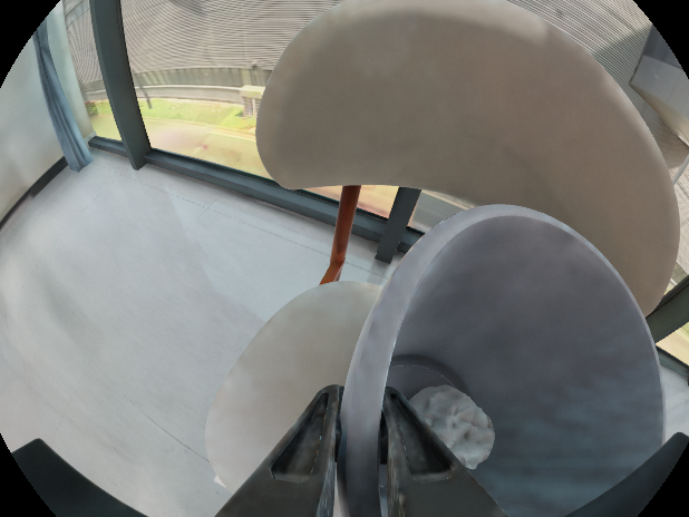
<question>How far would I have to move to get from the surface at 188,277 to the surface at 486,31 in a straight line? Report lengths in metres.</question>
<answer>~1.013 m</answer>
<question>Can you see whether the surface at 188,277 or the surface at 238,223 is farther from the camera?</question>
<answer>I'd go with the surface at 238,223.</answer>
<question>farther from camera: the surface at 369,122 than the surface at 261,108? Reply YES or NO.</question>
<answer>YES</answer>
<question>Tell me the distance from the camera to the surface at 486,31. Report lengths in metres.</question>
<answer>Estimated at 0.149 m.</answer>
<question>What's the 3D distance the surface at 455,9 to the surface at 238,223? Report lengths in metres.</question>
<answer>approx 1.029 m</answer>
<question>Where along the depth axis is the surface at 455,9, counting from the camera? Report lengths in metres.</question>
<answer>0.141 m or so.</answer>
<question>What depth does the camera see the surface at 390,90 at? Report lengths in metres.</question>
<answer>I'd estimate 0.199 m.</answer>
